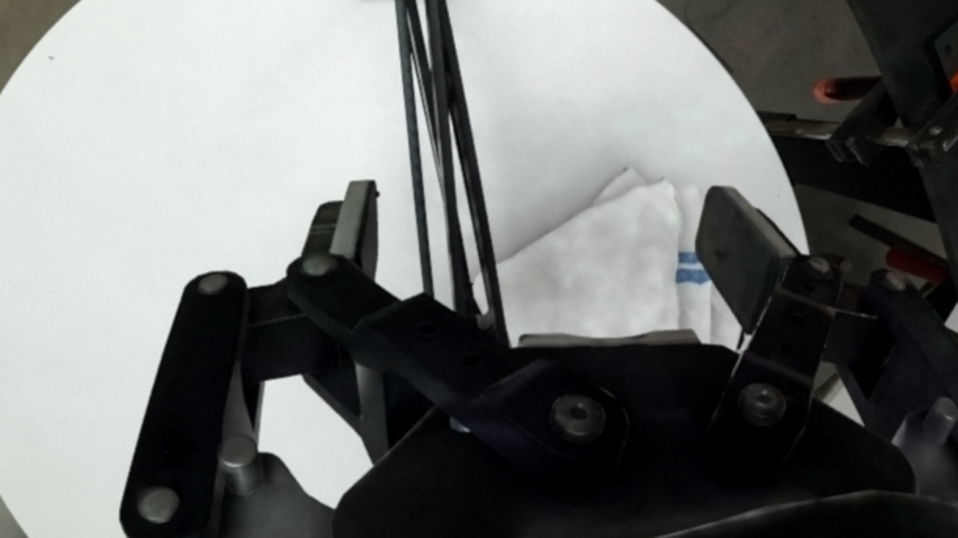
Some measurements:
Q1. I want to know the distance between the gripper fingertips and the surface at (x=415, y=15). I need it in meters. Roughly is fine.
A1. 0.14 meters.

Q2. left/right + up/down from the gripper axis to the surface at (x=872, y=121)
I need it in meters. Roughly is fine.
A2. 0.31 meters to the right, 0.05 meters down.

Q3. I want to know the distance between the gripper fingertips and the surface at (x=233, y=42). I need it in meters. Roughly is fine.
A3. 0.39 meters.

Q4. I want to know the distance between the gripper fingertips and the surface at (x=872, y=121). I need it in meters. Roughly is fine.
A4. 0.39 meters.

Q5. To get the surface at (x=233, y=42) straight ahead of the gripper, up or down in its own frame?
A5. Down.

